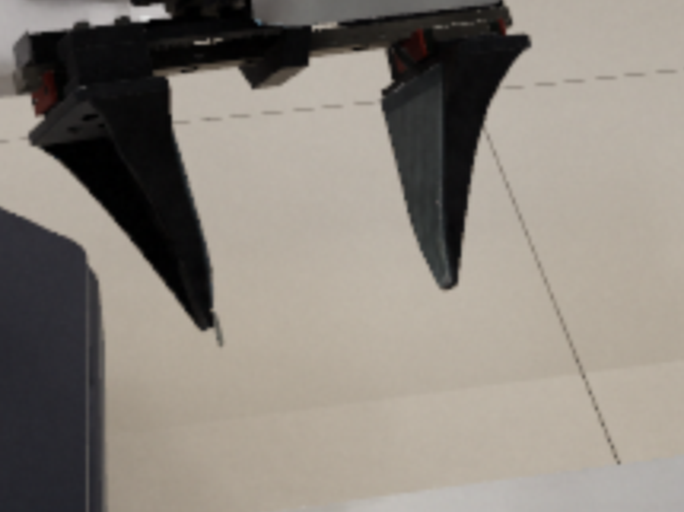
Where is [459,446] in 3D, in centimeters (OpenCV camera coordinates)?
(10.0, 16.2, 194.9)

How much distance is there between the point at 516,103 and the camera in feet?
7.766

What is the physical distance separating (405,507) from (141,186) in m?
0.174

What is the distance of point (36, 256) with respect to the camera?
6.244ft

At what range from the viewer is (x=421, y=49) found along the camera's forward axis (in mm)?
754

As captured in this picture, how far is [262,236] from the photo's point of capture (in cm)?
218.9

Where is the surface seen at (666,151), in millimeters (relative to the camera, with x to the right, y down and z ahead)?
(324, -105, 2297)

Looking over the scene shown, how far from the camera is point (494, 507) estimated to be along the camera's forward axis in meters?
0.809

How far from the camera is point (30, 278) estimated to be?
187.9 cm

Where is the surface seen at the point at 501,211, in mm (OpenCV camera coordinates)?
(153, -43, 2218)

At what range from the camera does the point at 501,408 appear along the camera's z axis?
6.521ft

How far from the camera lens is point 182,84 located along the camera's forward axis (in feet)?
7.875

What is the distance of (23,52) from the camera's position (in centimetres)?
70.3
